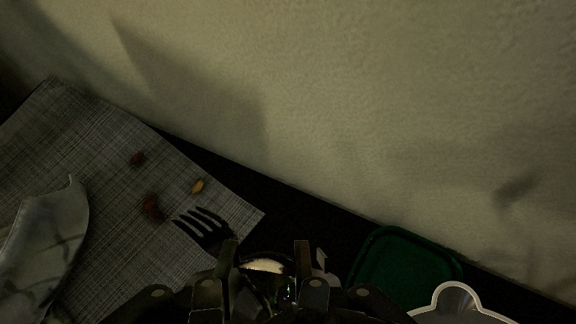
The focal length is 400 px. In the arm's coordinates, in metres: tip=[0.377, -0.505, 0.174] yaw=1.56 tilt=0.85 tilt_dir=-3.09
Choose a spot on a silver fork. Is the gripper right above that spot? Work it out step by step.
Silver fork: pixel (223, 232)
Going straight down, the gripper lands at: (287, 314)
Gap right in the image ≈ -0.030 m
Gap up in the image ≈ 0.024 m
Image right, in the arm's axes = (cos(yaw), sin(yaw)) = (cos(1.56), sin(1.56)) = (0.011, 1.000)
Image up, in the arm's axes = (-sin(yaw), cos(yaw)) = (-1.000, 0.011)
Move = gap right × image right + gap up × image up = -0.030 × (0.011, 1.000) + 0.024 × (-1.000, 0.011) = (-0.024, -0.030) m
Goal = tip + move = (0.377, -0.505) + (-0.024, -0.030) = (0.353, -0.535) m
Length of the move = √((-0.024)² + (-0.030)²) = 0.038 m
Lined up (within 0.02 m)? 0.038 ≥ 0.02, so no
